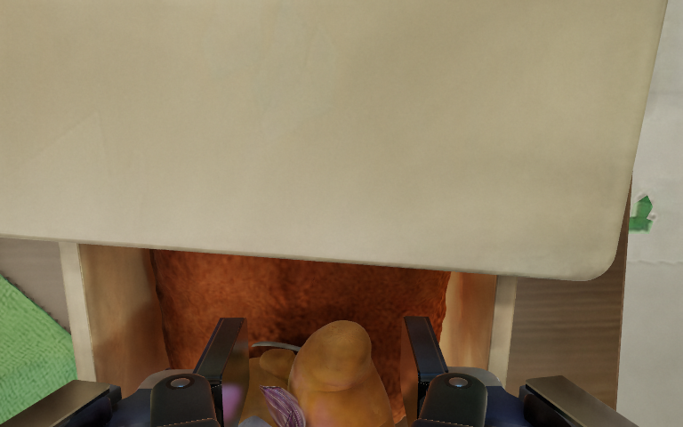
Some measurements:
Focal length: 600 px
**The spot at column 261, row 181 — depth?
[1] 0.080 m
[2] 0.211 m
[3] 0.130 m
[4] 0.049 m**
3

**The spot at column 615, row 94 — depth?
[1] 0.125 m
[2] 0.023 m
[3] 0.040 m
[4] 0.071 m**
1

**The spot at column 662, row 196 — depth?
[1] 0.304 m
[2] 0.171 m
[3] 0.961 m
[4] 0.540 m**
3

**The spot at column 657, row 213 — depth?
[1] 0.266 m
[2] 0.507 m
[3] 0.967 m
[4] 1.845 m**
3

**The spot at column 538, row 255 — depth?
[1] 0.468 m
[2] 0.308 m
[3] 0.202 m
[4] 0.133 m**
4

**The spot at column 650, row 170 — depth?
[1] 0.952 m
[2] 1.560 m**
1

